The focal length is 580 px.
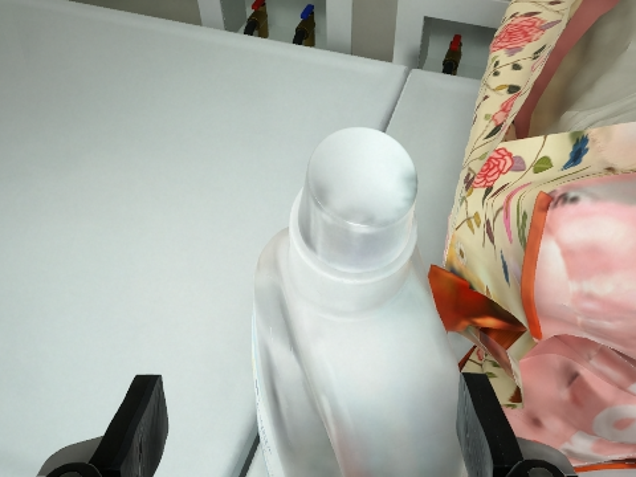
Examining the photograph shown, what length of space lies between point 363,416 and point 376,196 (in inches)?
3.62

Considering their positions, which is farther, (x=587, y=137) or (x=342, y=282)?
(x=587, y=137)

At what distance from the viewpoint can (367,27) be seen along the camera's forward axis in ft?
3.044

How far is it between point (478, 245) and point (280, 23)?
0.837 metres

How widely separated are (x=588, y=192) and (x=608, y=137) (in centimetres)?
3.3

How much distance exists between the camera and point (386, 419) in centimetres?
24.0

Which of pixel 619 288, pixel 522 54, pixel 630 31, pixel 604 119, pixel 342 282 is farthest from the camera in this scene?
pixel 522 54

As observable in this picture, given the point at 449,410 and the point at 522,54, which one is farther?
the point at 522,54

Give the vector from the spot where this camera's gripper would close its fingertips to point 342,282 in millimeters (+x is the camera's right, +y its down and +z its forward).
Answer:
(10, -25, 51)

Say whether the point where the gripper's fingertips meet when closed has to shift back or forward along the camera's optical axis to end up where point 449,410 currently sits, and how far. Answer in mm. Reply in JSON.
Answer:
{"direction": "forward", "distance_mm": 62}

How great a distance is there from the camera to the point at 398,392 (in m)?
0.242

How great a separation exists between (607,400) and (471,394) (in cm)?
28.5

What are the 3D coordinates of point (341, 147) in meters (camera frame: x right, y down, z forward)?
(0.009, -0.037, 0.234)

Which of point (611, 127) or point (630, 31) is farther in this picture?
point (630, 31)

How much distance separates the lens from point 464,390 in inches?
6.26

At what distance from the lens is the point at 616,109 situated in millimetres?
339

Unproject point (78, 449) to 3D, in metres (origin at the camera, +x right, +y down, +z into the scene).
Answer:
(-0.057, 0.051, 0.141)

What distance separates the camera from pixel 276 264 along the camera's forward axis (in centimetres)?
28.0

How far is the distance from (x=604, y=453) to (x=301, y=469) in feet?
0.760

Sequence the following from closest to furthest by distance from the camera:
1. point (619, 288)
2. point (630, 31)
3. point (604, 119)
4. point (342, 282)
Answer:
point (342, 282) → point (619, 288) → point (604, 119) → point (630, 31)

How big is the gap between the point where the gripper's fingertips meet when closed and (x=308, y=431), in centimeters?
11.9

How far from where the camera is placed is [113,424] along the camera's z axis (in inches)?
5.74

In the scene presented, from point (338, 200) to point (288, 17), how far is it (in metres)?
0.935

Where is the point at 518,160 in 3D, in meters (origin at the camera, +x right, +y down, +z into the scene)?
(0.114, -0.044, 0.325)

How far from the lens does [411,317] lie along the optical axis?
25.2 cm

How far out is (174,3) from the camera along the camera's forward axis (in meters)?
1.025

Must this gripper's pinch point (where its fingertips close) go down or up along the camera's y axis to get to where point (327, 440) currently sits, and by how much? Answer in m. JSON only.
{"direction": "down", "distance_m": 0.059}
